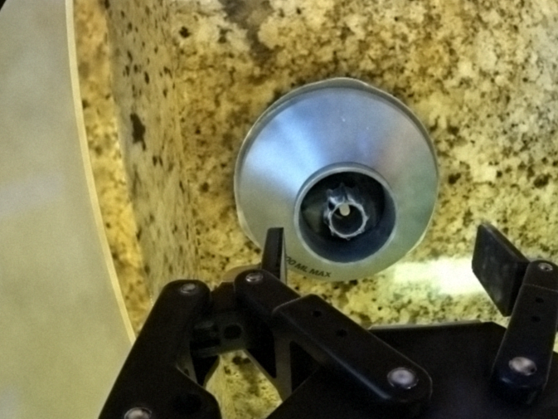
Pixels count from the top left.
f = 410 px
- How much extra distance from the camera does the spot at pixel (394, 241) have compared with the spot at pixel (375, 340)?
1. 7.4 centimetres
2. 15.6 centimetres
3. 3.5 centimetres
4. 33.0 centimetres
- 2
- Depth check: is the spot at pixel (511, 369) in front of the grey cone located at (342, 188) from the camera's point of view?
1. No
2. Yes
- 2
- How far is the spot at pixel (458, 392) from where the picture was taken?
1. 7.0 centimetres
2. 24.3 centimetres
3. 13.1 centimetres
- 1
